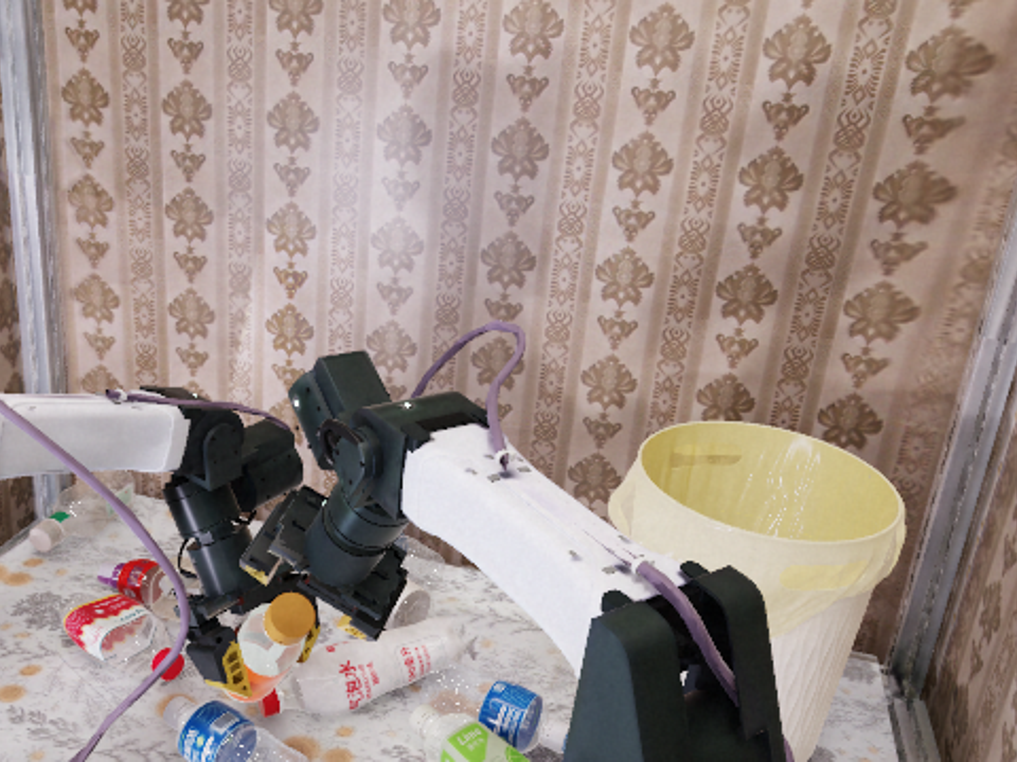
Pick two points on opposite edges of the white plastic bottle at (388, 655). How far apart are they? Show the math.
Actual size ≈ 21.4 cm
Endpoints: (279, 704), (457, 625)
Apparent size = √((457 − 279)² + (704 − 625)²) = 195 px
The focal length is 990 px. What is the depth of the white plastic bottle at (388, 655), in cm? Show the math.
Distance from the camera = focal length × actual size ÷ apparent size = 990 × 21.4 ÷ 195 = 108.6 cm
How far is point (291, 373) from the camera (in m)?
1.339
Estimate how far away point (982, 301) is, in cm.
111.3
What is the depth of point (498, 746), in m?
0.962
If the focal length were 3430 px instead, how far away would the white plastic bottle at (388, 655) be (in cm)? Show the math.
Distance from the camera = focal length × actual size ÷ apparent size = 3430 × 21.4 ÷ 195 = 376.4 cm
